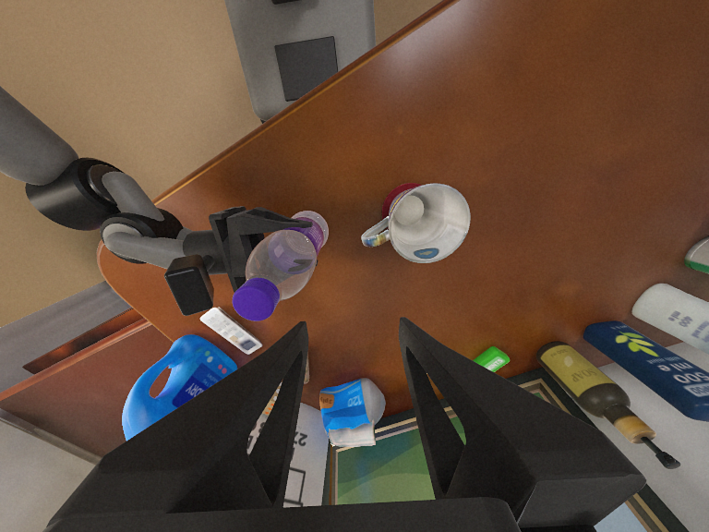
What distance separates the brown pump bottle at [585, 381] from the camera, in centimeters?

38.1 centimeters

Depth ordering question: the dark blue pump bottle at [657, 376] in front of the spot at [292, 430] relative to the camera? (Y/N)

N

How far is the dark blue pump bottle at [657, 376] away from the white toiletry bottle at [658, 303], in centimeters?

13.9 centimeters

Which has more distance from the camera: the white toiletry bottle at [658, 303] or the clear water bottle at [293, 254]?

the white toiletry bottle

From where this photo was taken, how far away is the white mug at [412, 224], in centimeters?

34.5 centimeters

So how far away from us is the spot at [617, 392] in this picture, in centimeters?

35.5 centimeters

